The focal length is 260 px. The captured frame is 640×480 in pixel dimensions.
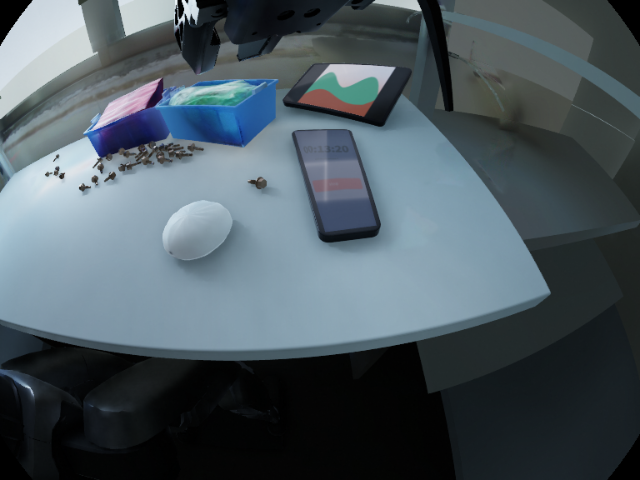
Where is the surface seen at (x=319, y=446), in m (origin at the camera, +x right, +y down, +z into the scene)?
(-0.001, 0.642, 0.625)

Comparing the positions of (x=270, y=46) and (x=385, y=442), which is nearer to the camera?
(x=270, y=46)

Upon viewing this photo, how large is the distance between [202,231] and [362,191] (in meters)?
0.129

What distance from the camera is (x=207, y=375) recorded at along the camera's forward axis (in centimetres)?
30.5

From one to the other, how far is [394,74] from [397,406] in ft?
2.912

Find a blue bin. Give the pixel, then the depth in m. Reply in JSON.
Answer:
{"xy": [212, 130], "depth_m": 0.263}

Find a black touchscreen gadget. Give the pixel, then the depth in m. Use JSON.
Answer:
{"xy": [372, 84], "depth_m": 0.309}

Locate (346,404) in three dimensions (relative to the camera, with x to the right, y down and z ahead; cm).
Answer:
(8.5, 53.0, 71.2)

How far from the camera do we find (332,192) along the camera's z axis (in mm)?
207

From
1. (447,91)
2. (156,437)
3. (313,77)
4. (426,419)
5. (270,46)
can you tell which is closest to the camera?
(447,91)

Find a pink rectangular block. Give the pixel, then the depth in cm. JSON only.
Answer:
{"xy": [147, 97], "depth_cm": 26.2}

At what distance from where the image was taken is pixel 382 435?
639 millimetres

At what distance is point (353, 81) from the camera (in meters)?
0.314

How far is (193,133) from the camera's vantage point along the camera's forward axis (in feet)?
0.915

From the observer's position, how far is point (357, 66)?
322 millimetres

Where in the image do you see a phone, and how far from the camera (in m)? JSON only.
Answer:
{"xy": [332, 155], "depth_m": 0.240}

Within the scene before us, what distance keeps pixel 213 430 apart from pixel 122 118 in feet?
2.878

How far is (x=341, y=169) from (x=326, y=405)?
768 millimetres

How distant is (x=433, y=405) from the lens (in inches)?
27.03

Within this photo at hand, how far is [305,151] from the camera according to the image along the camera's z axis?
0.245m

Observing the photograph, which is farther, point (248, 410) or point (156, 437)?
point (248, 410)
